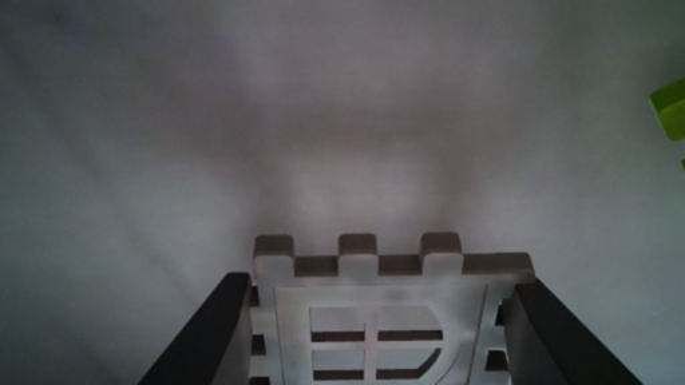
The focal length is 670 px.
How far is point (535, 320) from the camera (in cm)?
10.8
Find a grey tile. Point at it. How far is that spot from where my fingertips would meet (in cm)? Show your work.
Where the fingertips would meet: at (369, 291), depth ≈ 12.7 cm
Grey tile: at (297, 289), depth ≈ 12.0 cm
Ahead = object depth − fingertip depth = 12.0 − 12.7 = -0.7 cm
Right of the fingertips ≈ -1.3 cm
Down from the fingertips ≈ -0.1 cm
Distance = √(ahead² + right² + down²) = √((-0.7)² + (-1.3)² + (-0.1)²) = 1.5 cm
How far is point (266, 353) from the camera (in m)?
0.13
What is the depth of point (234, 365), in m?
0.11
